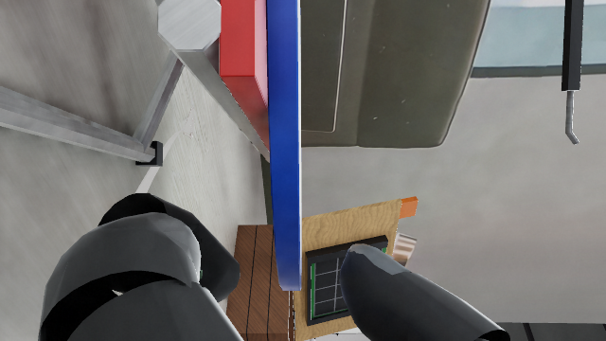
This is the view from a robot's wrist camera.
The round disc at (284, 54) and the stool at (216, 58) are 0.7 inches apart.
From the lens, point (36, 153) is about 5.8 inches away.
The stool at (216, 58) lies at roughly 2.7 inches from the camera.
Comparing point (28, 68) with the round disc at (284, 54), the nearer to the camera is the round disc at (284, 54).
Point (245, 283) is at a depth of 20.7 inches.
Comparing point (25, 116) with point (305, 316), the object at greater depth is point (305, 316).
